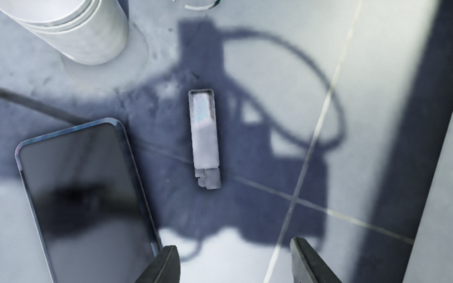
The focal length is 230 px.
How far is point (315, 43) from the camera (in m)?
0.20
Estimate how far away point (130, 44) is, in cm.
18.4
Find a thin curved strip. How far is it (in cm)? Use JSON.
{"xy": [217, 2], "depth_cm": 19.0}
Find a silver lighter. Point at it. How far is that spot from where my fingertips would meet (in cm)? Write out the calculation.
Where the fingertips would meet: at (234, 250), depth ~ 9.5 cm
Silver lighter: at (201, 152), depth ~ 17.5 cm
Forward = object depth - fingertip depth = 17.5 - 9.5 = 8.0 cm
Right of the fingertips ~ -2.2 cm
Down from the fingertips ~ -3.7 cm
Total distance = sqrt(forward**2 + right**2 + down**2) = sqrt(8.0**2 + (-2.2)**2 + (-3.7)**2) = 9.1 cm
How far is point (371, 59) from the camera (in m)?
0.20
